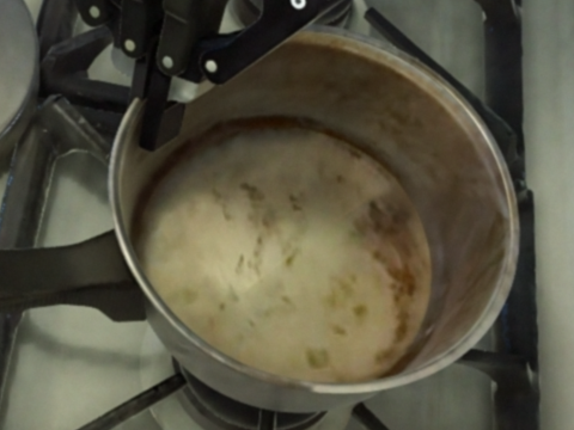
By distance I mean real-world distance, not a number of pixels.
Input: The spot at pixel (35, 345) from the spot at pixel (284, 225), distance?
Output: 134 mm.
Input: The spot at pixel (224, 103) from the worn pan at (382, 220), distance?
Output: 87 mm.
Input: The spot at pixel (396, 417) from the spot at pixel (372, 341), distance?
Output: 96 mm.
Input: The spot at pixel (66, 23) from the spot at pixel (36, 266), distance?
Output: 223 mm.
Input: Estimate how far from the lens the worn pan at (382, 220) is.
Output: 551 mm.
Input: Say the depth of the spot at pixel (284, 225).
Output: 540 mm.
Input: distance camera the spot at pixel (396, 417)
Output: 606 mm.
